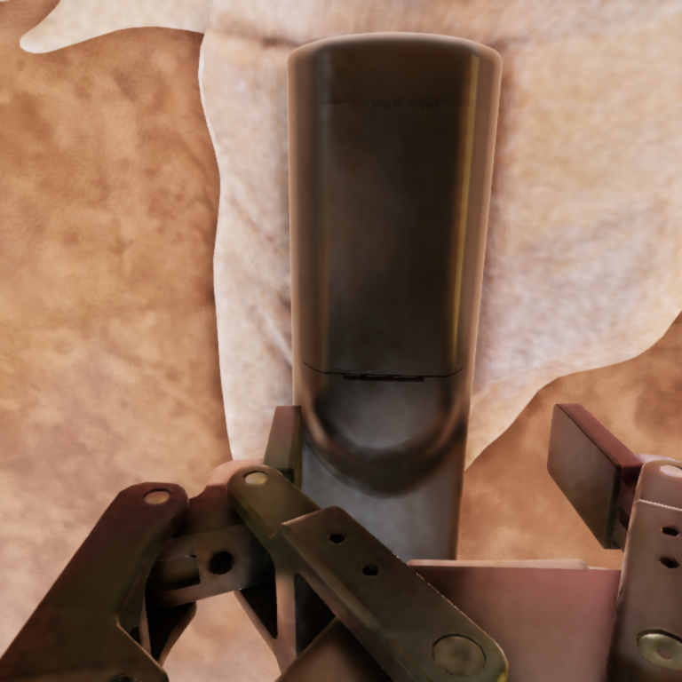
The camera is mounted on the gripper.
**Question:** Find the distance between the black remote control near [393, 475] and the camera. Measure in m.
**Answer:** 0.165 metres

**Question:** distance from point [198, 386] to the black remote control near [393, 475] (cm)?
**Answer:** 6.8 centimetres

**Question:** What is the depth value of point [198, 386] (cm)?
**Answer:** 18.6 centimetres

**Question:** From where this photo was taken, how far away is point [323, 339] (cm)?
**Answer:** 14.6 centimetres

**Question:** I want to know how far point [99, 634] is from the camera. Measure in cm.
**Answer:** 7.8 centimetres

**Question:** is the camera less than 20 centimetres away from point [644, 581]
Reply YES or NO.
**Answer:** YES

